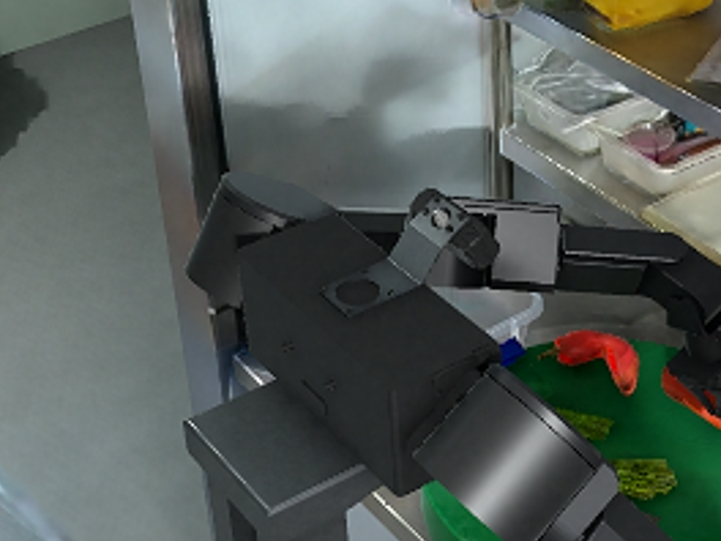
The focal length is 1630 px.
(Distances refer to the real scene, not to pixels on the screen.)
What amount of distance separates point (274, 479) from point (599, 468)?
0.948 feet

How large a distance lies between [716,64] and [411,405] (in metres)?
0.874

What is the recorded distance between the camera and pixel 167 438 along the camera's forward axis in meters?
3.424

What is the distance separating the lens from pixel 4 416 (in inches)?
138.52

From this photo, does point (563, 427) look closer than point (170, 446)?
Yes

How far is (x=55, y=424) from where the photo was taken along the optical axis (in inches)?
137.19

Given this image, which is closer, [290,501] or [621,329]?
[290,501]

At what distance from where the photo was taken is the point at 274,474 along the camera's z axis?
56.41 inches

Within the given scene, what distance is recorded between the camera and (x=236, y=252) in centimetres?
156.5

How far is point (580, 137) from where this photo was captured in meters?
2.305

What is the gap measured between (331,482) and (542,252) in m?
0.562

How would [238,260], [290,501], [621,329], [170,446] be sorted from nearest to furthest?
[290,501] < [238,260] < [621,329] < [170,446]

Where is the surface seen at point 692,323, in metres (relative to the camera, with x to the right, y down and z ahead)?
(0.387, 0.062, 1.906)

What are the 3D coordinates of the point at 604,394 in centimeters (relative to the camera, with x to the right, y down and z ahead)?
(31.6, 16.0, 211.9)

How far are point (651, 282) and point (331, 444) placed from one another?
614 mm

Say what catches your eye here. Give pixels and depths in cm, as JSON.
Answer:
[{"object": "translucent tub", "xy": [583, 140], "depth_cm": 230.7}]

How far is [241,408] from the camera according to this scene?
4.950ft

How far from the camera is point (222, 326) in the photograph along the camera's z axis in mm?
2323
